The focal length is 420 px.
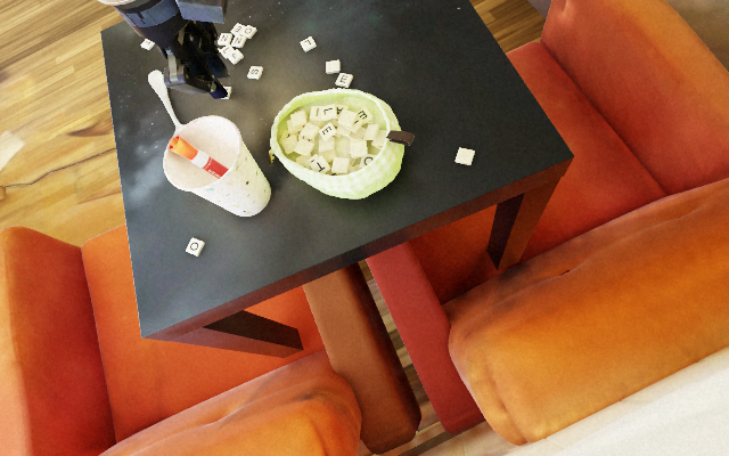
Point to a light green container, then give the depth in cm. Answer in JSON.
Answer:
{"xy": [373, 173], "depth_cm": 45.5}

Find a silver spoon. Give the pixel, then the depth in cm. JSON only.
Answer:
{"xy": [157, 86], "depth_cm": 63.9}

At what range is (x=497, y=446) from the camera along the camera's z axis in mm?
514

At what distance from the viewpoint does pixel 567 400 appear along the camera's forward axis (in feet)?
1.410

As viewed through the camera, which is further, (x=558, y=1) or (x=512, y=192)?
(x=558, y=1)

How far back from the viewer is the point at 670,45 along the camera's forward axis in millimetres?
761

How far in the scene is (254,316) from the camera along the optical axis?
728mm

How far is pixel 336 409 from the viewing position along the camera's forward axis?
541mm

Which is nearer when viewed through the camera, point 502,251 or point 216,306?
point 216,306

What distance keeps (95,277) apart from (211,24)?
2.661ft

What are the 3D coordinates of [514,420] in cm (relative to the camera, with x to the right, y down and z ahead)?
(16.0, 20.4, 44.5)

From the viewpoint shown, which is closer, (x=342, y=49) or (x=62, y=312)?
(x=342, y=49)

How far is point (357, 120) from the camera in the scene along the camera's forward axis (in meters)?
0.495

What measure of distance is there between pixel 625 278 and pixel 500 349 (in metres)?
0.169

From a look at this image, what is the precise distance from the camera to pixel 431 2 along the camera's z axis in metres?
0.590

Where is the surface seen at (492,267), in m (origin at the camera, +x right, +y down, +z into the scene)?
(0.274, 0.084, 0.894)

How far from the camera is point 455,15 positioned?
1.883ft

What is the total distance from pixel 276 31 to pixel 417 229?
381mm

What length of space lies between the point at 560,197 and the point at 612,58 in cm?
30.6
